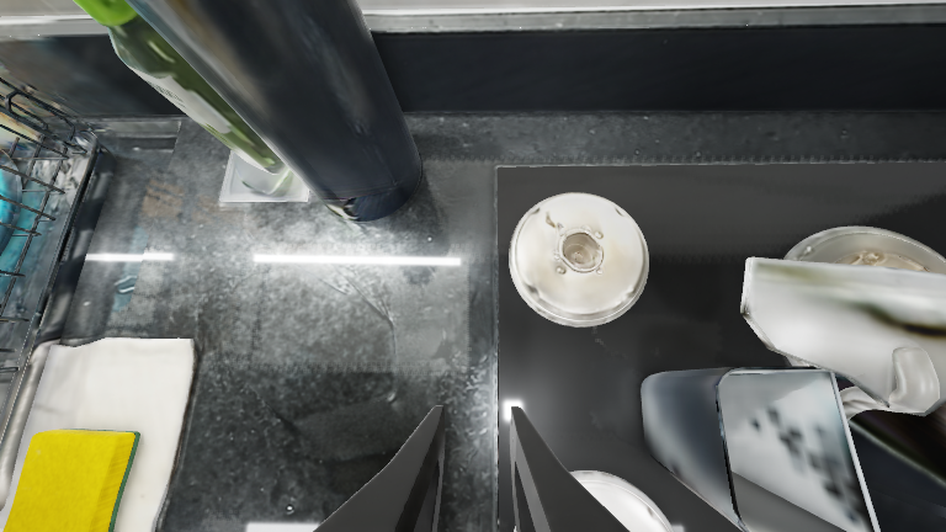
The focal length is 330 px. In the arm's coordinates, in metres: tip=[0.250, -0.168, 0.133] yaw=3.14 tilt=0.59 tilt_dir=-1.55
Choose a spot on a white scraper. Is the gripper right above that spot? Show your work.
White scraper: pixel (904, 317)
Spot straight below the gripper: (484, 375)
Gap right in the image ~ 0.217 m
Gap up in the image ~ 0.039 m
Image right, in the arm's axes = (cos(yaw), sin(yaw)) = (cos(3.14), sin(3.14)) = (-1.000, 0.002)
Image up, in the arm's axes = (-sin(yaw), cos(yaw)) = (-0.002, -1.000)
Move = gap right * image right + gap up * image up = 0.217 * (-1.000, 0.002) + 0.039 * (-0.002, -1.000) = (-0.217, -0.039) m
Target = tip + move = (0.250, -0.168) + (-0.217, -0.039) = (0.033, -0.207) m
Length of the move = sqrt((-0.217)**2 + (-0.039)**2) = 0.220 m
Lined up (within 0.02 m)? 0.220 >= 0.02, so no
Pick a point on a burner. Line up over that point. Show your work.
Burner: pixel (578, 256)
Spot straight below the gripper: (484, 375)
Gap right in the image ~ 0.091 m
Gap up in the image ~ 0.110 m
Image right, in the arm's axes = (cos(yaw), sin(yaw)) = (cos(3.14), sin(3.14)) = (-1.000, 0.002)
Image up, in the arm's axes = (-sin(yaw), cos(yaw)) = (-0.002, -1.000)
Move = gap right * image right + gap up * image up = 0.091 * (-1.000, 0.002) + 0.110 * (-0.002, -1.000) = (-0.091, -0.110) m
Target = tip + move = (0.250, -0.168) + (-0.091, -0.110) = (0.159, -0.278) m
Length of the move = sqrt((-0.091)**2 + (-0.110)**2) = 0.143 m
Lined up already (within 0.02 m)? 0.143 >= 0.02, so no
